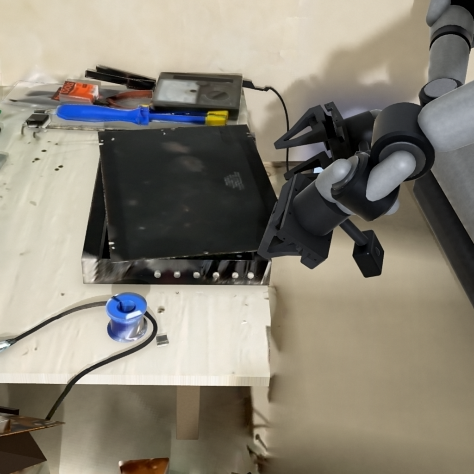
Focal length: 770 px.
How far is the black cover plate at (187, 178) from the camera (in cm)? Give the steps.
Real size ≈ 24.3 cm
Edge pixels: (104, 197), (271, 184)
Size in pixels = √((271 − 104)² + (197 − 184)²) = 168 px
Depth = focal length × real size / size in pixels = 770 × 24.3 / 168 = 111.4 cm
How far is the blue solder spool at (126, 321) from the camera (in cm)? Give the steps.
Real size ≈ 6.2 cm
Edge pixels: (126, 292), (127, 342)
Size in pixels = √((127 − 126)² + (342 − 292)²) = 50 px
Depth = focal length × real size / size in pixels = 770 × 6.2 / 50 = 95.5 cm
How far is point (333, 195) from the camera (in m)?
0.805
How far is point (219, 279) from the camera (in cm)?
101.2
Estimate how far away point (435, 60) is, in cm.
117.6
